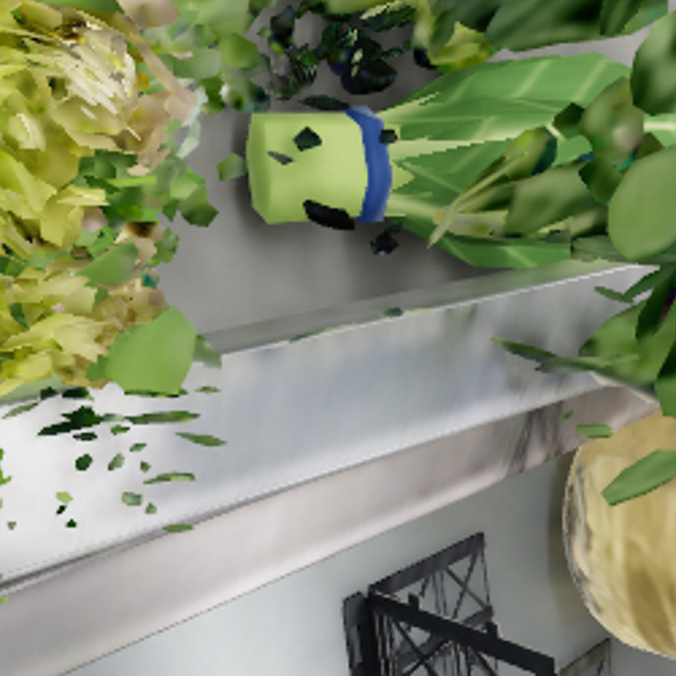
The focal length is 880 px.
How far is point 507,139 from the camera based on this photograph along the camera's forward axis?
0.386 meters

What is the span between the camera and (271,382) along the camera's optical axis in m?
0.282

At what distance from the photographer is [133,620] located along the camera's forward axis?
12.34 inches

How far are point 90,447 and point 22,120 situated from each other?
98 mm

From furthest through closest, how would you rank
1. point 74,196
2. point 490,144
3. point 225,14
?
1. point 490,144
2. point 225,14
3. point 74,196

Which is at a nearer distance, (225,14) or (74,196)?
(74,196)

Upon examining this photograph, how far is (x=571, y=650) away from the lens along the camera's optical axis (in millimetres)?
606

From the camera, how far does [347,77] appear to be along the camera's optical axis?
361 mm

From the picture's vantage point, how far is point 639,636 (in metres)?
0.569

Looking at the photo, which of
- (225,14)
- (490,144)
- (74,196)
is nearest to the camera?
(74,196)

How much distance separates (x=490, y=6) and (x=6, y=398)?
222 millimetres

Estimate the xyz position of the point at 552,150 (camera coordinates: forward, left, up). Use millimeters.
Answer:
(347, -82, 73)

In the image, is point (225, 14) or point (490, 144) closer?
point (225, 14)

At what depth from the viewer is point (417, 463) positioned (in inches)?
16.19

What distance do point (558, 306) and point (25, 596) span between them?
22.7cm

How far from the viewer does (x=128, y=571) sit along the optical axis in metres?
0.311

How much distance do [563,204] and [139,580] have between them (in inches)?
7.91

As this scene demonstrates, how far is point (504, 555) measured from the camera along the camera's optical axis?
1.828 ft

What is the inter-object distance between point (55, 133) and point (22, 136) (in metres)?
0.024

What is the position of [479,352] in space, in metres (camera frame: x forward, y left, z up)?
(0.338, -0.052, -0.005)

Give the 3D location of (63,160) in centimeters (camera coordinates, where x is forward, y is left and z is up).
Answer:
(21.8, 7.1, 4.6)
